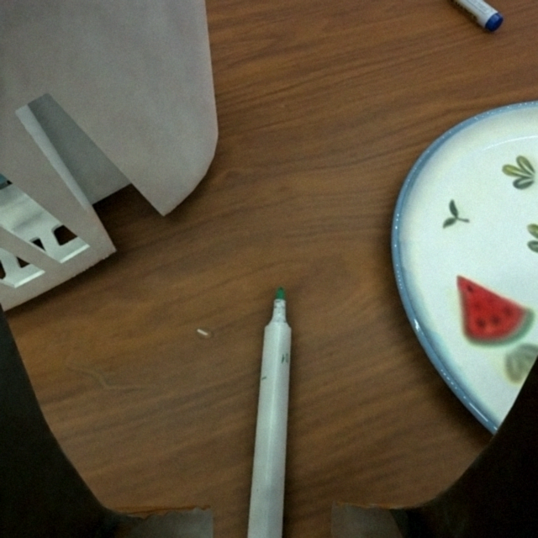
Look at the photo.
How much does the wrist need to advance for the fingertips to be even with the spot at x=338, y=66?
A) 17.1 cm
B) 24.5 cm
A
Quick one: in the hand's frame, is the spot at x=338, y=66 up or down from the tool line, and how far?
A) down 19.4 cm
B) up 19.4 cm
B
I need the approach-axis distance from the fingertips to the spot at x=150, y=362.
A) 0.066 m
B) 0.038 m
A
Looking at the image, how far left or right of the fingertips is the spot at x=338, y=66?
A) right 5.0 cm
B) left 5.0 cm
A
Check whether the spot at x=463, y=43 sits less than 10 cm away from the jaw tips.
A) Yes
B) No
B
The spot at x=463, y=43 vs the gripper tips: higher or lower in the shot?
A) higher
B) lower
A
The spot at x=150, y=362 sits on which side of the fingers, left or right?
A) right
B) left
B
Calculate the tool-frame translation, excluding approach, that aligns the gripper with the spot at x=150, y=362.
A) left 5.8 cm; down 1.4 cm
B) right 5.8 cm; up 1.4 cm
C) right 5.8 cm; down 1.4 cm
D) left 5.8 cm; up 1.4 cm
D
